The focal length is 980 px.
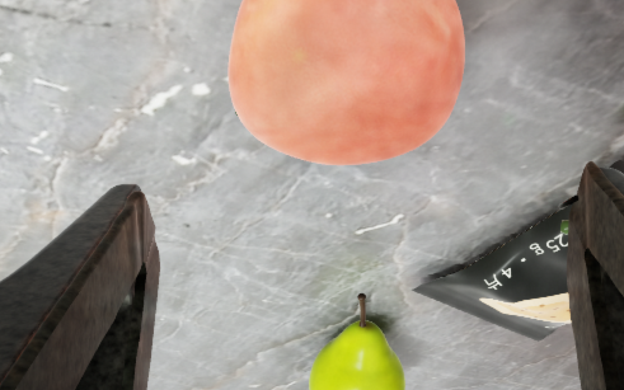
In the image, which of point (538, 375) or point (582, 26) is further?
point (538, 375)

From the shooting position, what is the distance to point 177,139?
0.243 metres

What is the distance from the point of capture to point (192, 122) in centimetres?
23.7

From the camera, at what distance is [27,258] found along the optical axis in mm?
292

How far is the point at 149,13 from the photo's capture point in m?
0.208

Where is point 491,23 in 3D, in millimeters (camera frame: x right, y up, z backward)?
(38, 36, -207)

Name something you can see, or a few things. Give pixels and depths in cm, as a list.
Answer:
- green fake pear (337,380): 30.5 cm

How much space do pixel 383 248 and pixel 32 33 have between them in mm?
116

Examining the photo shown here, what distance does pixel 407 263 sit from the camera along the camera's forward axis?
0.944ft

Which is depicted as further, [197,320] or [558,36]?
[197,320]

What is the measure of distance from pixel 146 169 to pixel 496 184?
90 millimetres

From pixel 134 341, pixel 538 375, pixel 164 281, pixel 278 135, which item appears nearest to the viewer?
pixel 134 341

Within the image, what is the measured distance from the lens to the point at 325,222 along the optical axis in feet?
0.891

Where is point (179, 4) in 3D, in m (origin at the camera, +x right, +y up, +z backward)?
(-0.028, 0.040, -0.205)

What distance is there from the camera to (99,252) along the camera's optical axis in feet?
0.398

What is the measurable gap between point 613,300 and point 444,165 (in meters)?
0.112

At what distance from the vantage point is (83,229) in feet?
0.422

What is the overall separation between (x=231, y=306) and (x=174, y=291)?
0.76 inches
